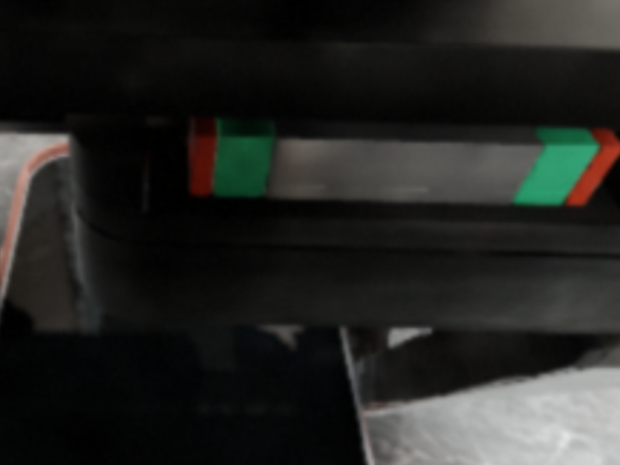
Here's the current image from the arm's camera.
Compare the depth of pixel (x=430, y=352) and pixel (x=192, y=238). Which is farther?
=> Pixel (x=430, y=352) is the more distant one.
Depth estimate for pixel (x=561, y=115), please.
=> Maybe 4.6 cm.
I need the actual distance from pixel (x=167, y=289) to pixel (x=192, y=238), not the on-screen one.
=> It's about 0.6 cm.
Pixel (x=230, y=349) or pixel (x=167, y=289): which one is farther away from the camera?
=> That's pixel (x=230, y=349).
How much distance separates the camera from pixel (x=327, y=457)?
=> That's 11.5 cm.
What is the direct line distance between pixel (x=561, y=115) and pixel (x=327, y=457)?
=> Best guess: 8.4 cm.
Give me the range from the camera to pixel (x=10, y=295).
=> Somewhere near 12.0 cm.
